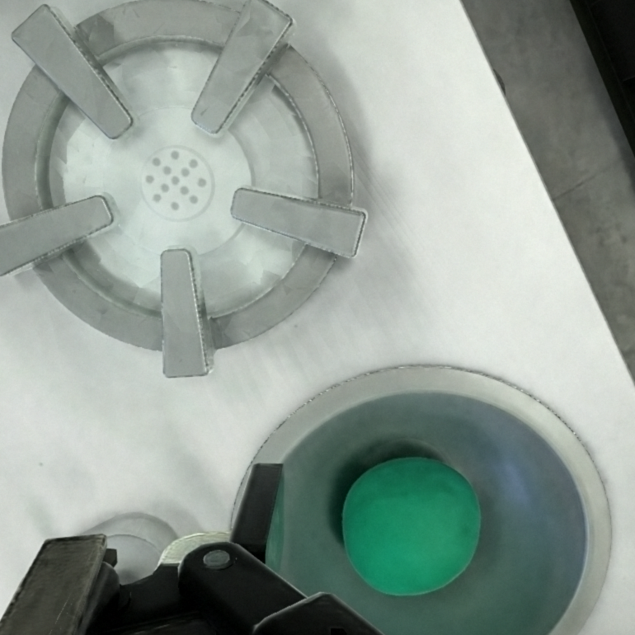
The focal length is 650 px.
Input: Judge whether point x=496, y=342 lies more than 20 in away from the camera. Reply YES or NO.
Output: NO
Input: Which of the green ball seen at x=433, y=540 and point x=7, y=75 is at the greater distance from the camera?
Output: That's the green ball seen at x=433, y=540.
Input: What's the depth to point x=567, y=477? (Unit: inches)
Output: 11.0 in.
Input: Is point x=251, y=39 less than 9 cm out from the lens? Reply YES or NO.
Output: NO
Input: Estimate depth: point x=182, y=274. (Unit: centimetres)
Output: Approximately 23.8 cm.
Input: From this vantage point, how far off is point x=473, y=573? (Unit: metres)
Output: Roughly 0.333 m.
